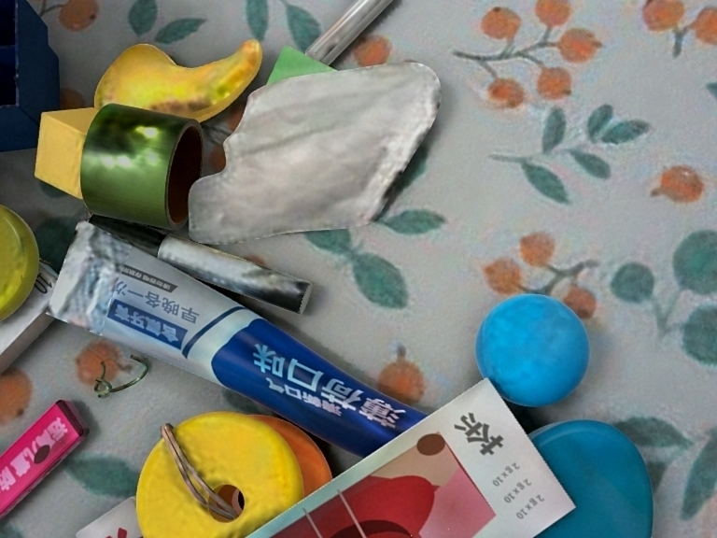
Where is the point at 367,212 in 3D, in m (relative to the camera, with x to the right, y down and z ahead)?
(0.005, -0.030, 0.383)

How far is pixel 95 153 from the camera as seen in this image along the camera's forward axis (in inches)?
13.31

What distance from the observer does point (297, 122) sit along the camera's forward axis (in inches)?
14.73

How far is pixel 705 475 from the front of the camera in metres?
0.355

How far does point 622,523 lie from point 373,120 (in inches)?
8.88

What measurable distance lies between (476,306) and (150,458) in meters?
0.175

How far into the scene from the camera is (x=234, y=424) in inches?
12.95

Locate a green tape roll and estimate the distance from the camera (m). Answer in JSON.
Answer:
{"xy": [148, 166], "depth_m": 0.337}

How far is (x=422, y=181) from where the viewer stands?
1.285 ft

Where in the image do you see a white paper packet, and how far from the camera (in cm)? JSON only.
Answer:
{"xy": [290, 159], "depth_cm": 37.3}

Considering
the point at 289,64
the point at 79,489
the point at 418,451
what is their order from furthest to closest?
the point at 289,64
the point at 79,489
the point at 418,451

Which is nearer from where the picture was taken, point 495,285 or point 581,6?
point 495,285

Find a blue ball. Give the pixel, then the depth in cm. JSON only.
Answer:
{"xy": [514, 346], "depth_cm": 32.2}

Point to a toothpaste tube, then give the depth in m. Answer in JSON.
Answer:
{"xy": [258, 357], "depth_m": 0.342}

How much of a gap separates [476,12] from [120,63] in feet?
0.654

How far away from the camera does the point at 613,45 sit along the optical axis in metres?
0.408

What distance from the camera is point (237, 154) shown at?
0.370 m

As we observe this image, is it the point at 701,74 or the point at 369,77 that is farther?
the point at 701,74

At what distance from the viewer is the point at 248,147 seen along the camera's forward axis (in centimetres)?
37.0

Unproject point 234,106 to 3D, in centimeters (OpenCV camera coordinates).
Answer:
(-6.9, -9.0, 40.4)

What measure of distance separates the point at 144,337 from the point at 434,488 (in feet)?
0.507
